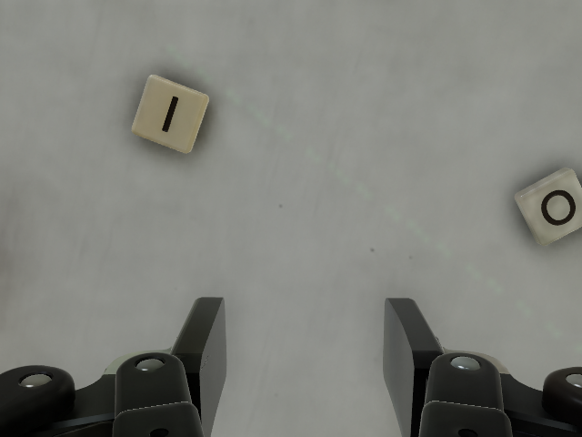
> Note to self: check how much farther the spot at (155, 126) is from the camera than the spot at (440, 412). Measure in mm. Reply in plain English.
The spot at (155, 126) is 101 mm farther back.
> i need the depth for the spot at (484, 86)
Measure in mm. Reply in plain English.
Somewhere near 187 mm.
> Determine the distance from the spot at (90, 256) to the spot at (440, 412). Measure in mm. Reply in plain English.
About 145 mm apart.
> Checking: how far is the spot at (17, 180) from my camera right now? Measure in mm. Reply in plain English.
Estimated at 192 mm.
> How far is the spot at (492, 65) located from the spot at (268, 274)? Measure in mm. Reply in plain English.
I'd say 98 mm.
> please estimate depth for the spot at (492, 65)
Measure in mm. Reply in plain English.
185 mm.
